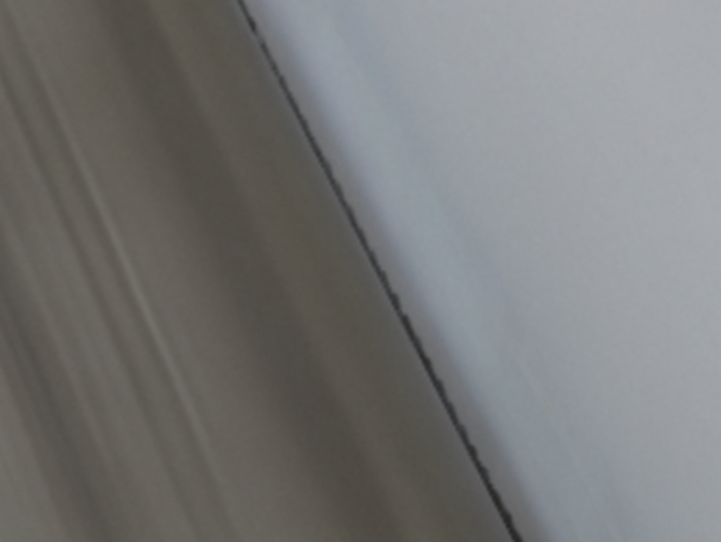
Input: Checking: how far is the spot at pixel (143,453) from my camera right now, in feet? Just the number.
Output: 11.1
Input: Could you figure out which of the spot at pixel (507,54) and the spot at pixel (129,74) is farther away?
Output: spot at pixel (129,74)
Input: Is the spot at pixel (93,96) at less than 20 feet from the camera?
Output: yes
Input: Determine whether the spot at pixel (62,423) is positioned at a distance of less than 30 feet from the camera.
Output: yes
